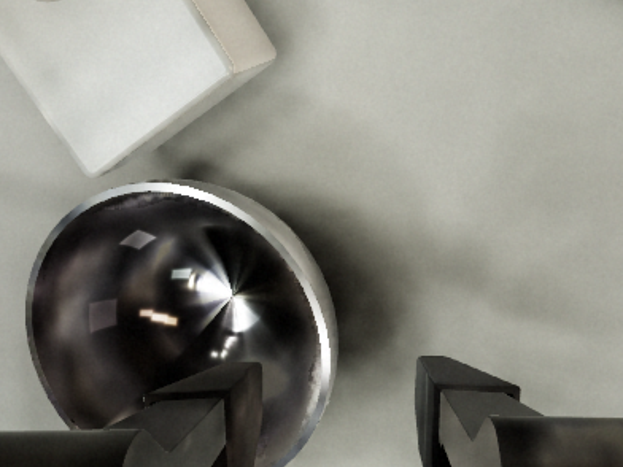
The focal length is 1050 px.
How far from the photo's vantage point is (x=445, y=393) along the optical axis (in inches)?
6.14

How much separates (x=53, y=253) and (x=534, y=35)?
0.322 feet

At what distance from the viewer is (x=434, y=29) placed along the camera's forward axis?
0.633ft

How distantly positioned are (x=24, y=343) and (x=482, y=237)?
0.360 feet

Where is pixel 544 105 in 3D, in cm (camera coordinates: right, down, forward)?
(4.3, -2.4, 19.0)

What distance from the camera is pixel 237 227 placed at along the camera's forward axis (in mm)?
211

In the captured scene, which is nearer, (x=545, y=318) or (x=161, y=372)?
(x=545, y=318)

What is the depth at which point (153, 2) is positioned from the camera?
185 millimetres

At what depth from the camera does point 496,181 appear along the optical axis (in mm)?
197

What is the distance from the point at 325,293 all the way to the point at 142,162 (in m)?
0.056

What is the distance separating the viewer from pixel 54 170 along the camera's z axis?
22.8 cm

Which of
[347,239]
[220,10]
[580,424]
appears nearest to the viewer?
[580,424]

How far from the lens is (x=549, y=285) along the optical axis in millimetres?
199

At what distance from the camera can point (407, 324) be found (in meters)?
0.211

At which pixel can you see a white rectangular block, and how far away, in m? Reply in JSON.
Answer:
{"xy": [132, 70], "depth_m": 0.190}

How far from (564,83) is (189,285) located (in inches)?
3.47

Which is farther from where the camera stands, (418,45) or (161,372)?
(161,372)

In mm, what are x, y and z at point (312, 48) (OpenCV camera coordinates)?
(0, -36, 202)
